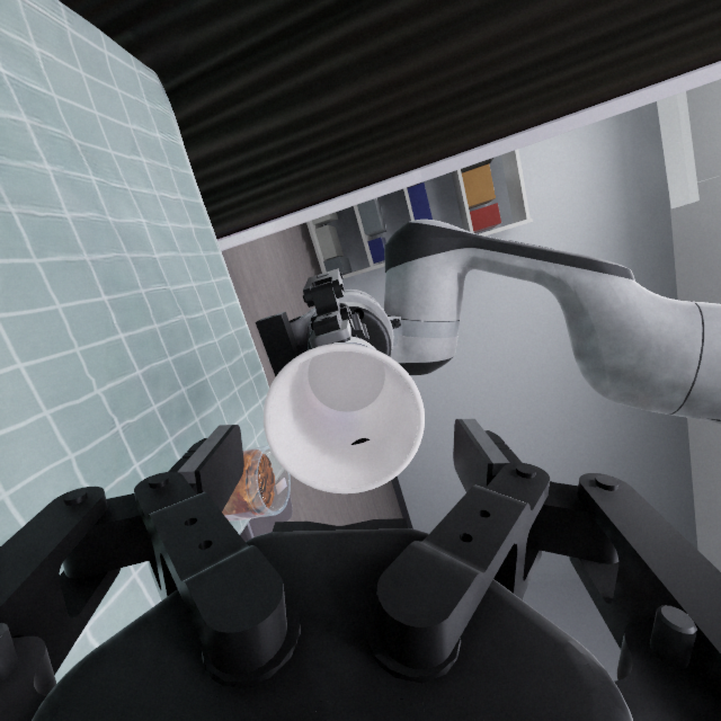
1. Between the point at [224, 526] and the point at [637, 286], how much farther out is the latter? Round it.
About 27 cm.
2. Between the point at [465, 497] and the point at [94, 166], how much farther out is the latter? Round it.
About 29 cm.
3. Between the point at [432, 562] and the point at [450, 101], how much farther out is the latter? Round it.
About 59 cm.
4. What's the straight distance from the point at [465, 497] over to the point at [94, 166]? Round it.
About 48 cm.
